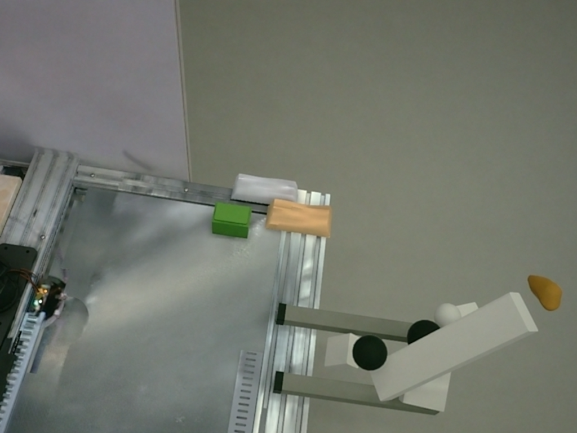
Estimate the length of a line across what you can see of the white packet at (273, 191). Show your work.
Physical size ≈ 12.9 cm
Edge pixels: (233, 186), (298, 194)
Size in the image = √((298 - 233)² + (194 - 186)²) = 65 px
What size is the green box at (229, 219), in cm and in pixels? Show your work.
Physical size ≈ 7.2 cm
Edge pixels: (212, 217), (250, 223)
Size in the image = √((250 - 212)² + (223 - 217)²) = 38 px
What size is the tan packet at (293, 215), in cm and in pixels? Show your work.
Physical size ≈ 12.7 cm
Edge pixels: (267, 212), (331, 221)
Size in the image = √((331 - 267)² + (221 - 212)²) = 65 px
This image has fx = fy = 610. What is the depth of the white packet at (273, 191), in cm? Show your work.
Distance = focal length × physical size / size in the image = 610 × 12.9 / 65 = 121.1 cm
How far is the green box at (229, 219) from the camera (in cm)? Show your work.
Distance = focal length × physical size / size in the image = 610 × 7.2 / 38 = 115.6 cm
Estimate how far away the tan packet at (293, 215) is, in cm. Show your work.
Distance = focal length × physical size / size in the image = 610 × 12.7 / 65 = 119.2 cm
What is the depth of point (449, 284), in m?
2.019
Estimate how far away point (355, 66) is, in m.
2.472
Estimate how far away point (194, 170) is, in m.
2.148
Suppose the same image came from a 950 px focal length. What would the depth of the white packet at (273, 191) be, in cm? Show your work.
Distance = focal length × physical size / size in the image = 950 × 12.9 / 65 = 188.5 cm
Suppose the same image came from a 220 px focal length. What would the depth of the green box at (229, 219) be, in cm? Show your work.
Distance = focal length × physical size / size in the image = 220 × 7.2 / 38 = 41.7 cm
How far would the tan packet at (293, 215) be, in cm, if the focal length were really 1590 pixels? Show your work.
Distance = focal length × physical size / size in the image = 1590 × 12.7 / 65 = 310.7 cm
